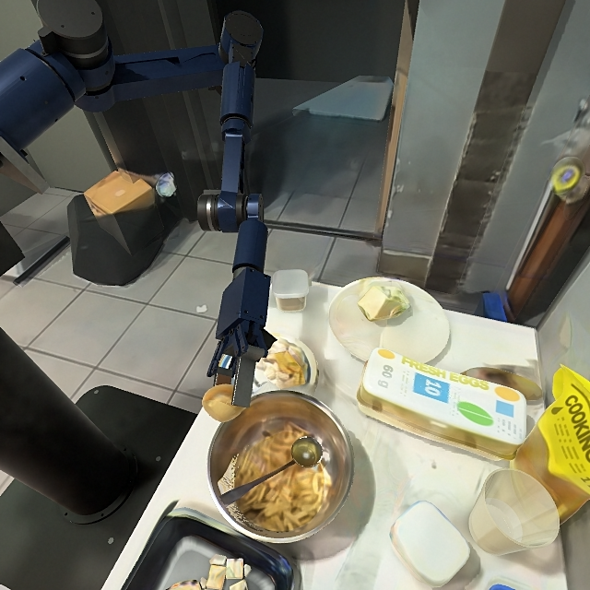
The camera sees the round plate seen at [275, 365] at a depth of 28.9 inches.
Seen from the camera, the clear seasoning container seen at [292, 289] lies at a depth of 31.8 inches.
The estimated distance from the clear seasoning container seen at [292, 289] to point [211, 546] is 19.0 inches.
